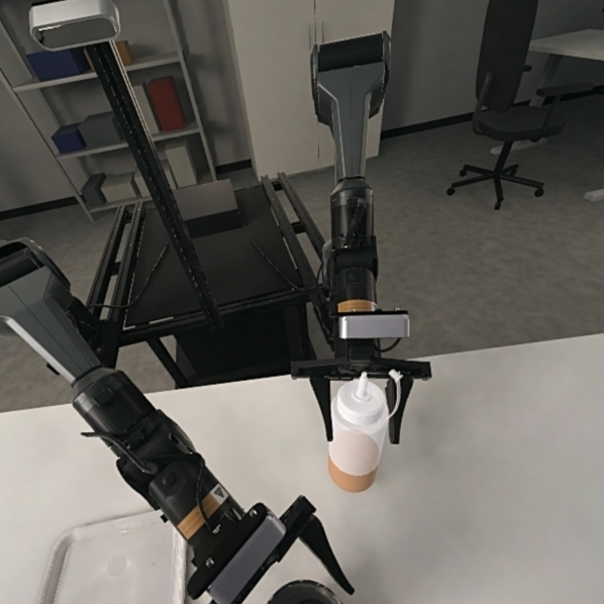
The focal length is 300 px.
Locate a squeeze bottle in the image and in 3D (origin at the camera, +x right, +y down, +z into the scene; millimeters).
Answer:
(344, 465), at (53, 212, 371)

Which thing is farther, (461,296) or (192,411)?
(461,296)

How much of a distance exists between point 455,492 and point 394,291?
1.480 meters

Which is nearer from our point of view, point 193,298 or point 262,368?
point 193,298

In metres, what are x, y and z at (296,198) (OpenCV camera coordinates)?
(-0.030, -0.360, 1.143)

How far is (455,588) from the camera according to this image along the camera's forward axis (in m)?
0.337

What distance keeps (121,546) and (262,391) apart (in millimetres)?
302

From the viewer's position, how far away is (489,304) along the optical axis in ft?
5.570

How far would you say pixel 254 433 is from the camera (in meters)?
0.487

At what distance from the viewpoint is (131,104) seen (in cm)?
41.8

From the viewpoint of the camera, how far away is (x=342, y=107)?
0.406 metres

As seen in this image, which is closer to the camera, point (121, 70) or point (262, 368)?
point (121, 70)

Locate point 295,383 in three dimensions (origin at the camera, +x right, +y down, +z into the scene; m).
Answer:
(-0.016, 0.158, 0.556)

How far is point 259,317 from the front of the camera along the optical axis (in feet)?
3.357

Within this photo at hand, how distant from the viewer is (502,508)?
39.6 cm

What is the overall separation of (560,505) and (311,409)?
35.4 cm

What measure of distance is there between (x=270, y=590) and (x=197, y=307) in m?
0.609

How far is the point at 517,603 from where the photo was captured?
1.073 ft
